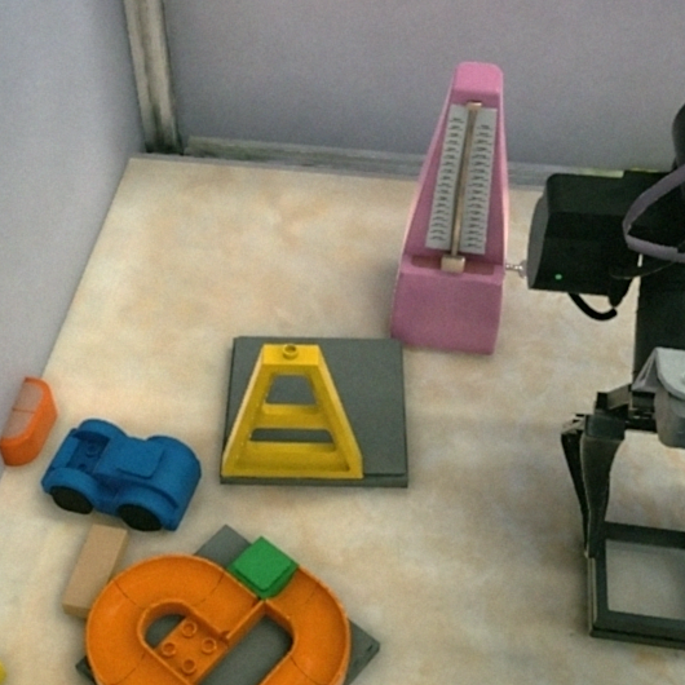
what is distance of the blue toy car near (97, 447) to the camera
Give it in inches. Just the number.
=> 27.4
is the camera less than 62 in away from the yellow toy near (335, 454)
(yes/no)
=> yes
Which of these two is further from the camera: the point at (150, 290), the point at (619, 498)?
=> point at (150, 290)
Less than 50 in between the lens and the pink metronome near (450, 248)? (yes/no)
=> yes
If you stretched a string from the pink metronome near (450, 248) straight to the yellow toy near (335, 454), how long would it be? Give it in inches. Just the number.
=> 7.0
Verify: the point at (107, 349) has smaller depth from the camera than the point at (176, 126). (yes/no)
=> yes
camera to the point at (505, 215) distance pls
Give it in inches. Just the number.
=> 29.9
Please tell me the depth of the point at (246, 375) as seen from the camera. Give it in inches. Just the number.
=> 29.6
